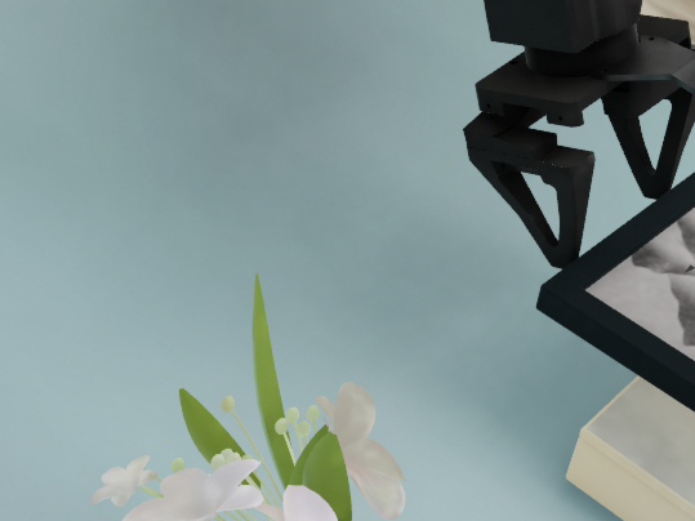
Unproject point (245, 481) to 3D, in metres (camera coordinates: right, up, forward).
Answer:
(-0.045, -0.097, 1.100)

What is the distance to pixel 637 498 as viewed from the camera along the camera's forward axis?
1.249 metres

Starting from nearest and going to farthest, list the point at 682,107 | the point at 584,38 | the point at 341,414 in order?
the point at 341,414 < the point at 584,38 < the point at 682,107

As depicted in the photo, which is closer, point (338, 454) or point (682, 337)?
point (338, 454)

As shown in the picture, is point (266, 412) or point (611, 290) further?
point (611, 290)

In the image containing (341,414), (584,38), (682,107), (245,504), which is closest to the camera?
(245,504)

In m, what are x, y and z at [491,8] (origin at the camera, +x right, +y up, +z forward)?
(0.071, 0.124, 1.236)

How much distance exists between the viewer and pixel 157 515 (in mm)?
1008

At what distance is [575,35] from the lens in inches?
47.63

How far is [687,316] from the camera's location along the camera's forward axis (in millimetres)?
1254

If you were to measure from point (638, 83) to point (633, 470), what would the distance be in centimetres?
19.1

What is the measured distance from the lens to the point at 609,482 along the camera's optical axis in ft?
4.121

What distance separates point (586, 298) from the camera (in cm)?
124.8

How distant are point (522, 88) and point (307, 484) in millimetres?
273

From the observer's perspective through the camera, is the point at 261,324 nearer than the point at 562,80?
Yes

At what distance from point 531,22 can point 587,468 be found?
0.226 m

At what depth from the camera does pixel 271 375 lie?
1136mm

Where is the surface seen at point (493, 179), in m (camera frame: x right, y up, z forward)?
(0.073, 0.040, 1.262)

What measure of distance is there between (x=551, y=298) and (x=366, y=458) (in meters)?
0.198

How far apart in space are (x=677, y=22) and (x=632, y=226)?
0.351 ft

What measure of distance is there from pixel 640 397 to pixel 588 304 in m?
0.062

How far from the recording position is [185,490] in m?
1.022

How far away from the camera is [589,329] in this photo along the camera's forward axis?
1.241 m
